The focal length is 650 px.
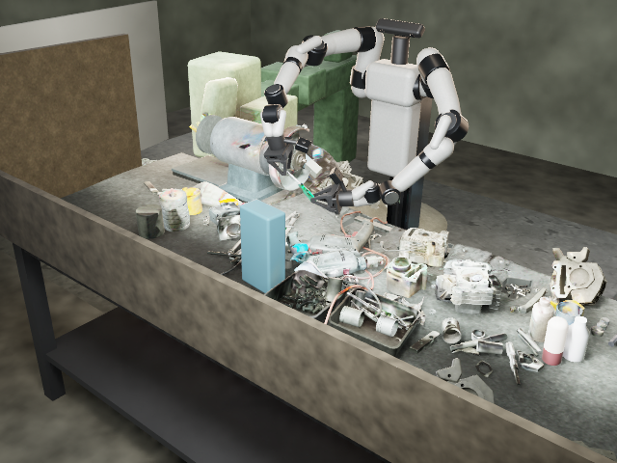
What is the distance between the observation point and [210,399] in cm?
236.8

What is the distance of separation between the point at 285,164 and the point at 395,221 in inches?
28.94

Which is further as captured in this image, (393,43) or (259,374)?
(393,43)

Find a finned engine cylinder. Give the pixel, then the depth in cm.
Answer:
(483, 288), 177.3 cm

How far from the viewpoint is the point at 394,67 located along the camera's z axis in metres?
2.250

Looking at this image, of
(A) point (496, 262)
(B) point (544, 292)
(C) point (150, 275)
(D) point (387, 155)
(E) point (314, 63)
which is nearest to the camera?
(C) point (150, 275)

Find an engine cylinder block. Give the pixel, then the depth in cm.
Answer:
[405,285], 189.3 cm

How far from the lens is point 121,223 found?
2.335m

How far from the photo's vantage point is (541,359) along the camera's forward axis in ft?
5.464

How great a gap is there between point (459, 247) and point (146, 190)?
48.13 inches

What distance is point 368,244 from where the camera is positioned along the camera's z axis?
7.238ft

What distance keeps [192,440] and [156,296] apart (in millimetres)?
652

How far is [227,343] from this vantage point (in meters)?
1.662

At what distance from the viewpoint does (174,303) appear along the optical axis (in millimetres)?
1754

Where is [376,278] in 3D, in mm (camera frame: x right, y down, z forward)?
(208, 143, 2007)

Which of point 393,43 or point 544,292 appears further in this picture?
point 393,43

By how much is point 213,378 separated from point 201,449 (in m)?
0.354

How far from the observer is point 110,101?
256.7 cm

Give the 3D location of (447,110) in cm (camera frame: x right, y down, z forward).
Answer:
(42.9, -37.3, 201.6)
